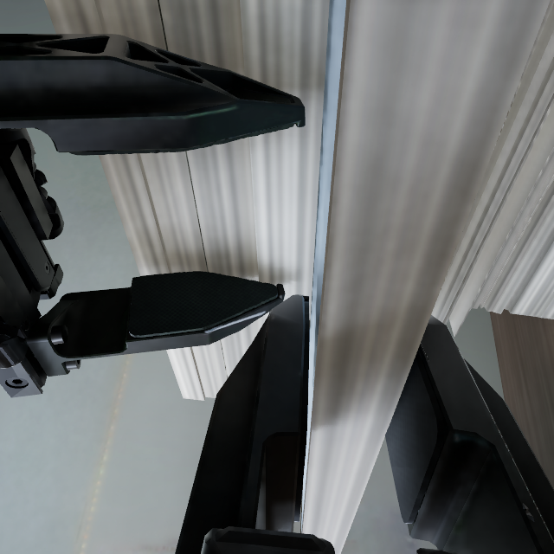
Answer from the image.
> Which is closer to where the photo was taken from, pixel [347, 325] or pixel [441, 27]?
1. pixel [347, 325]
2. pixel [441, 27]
2
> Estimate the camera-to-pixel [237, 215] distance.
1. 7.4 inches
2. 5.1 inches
2
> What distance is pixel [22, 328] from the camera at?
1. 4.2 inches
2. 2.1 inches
1
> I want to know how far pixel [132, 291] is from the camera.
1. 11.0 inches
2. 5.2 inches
2
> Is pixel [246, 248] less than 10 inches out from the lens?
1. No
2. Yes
2
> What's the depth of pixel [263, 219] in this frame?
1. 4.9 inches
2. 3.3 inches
1
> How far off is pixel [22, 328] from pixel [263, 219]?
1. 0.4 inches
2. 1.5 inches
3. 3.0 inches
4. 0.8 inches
3
